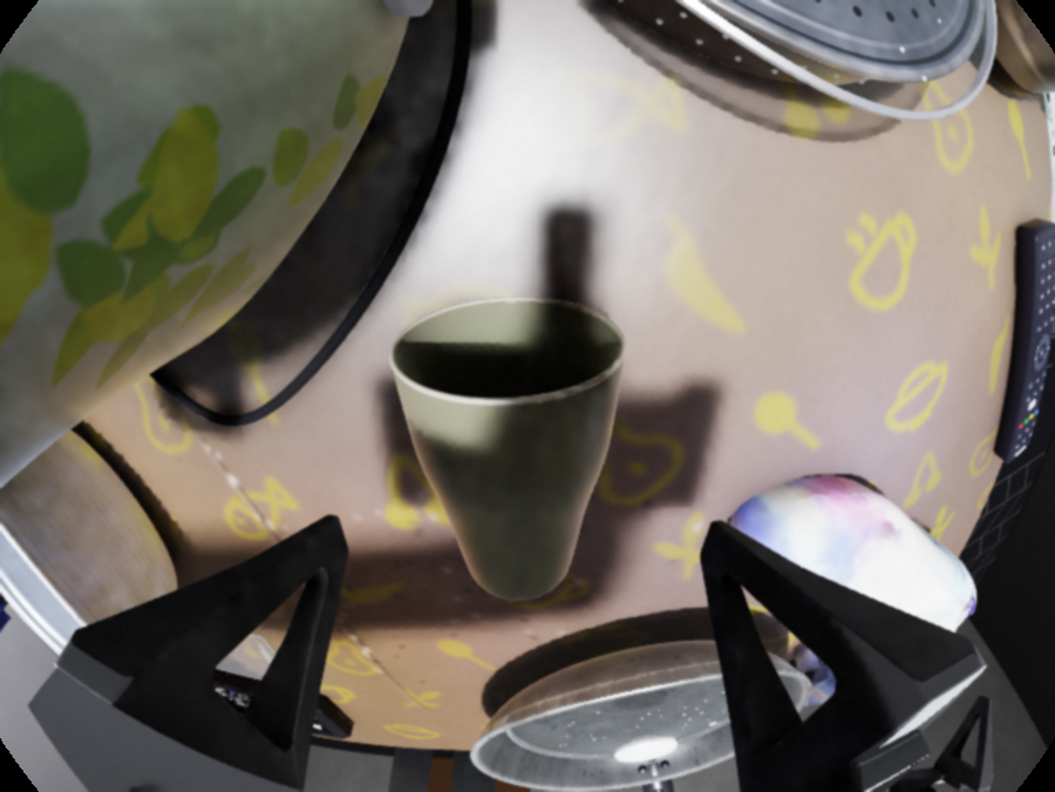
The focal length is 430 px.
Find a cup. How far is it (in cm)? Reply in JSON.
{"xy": [519, 499], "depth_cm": 12.8}
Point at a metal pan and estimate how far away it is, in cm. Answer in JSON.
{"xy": [585, 675], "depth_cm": 22.7}
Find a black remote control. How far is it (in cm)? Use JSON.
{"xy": [1018, 398], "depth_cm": 17.5}
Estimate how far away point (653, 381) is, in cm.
18.7
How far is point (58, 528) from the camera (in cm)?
14.1
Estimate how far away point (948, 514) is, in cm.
24.4
